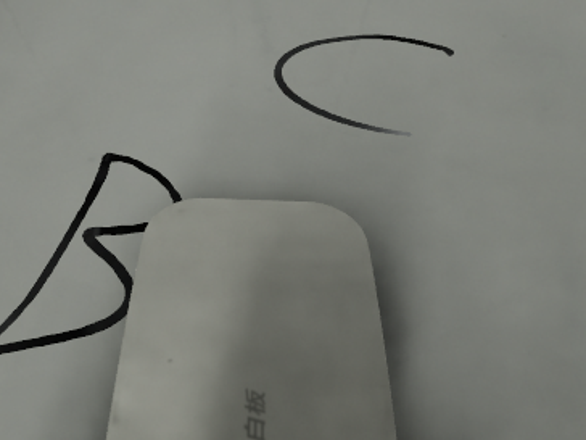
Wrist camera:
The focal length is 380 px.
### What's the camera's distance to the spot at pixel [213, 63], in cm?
17.4 centimetres from the camera.

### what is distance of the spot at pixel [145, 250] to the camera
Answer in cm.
Its depth is about 9.2 centimetres.

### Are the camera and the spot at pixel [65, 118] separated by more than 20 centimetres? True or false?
False

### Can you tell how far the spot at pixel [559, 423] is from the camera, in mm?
That's 110 millimetres.

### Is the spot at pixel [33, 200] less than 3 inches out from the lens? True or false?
False

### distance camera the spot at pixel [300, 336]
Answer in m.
Close to 0.082 metres.

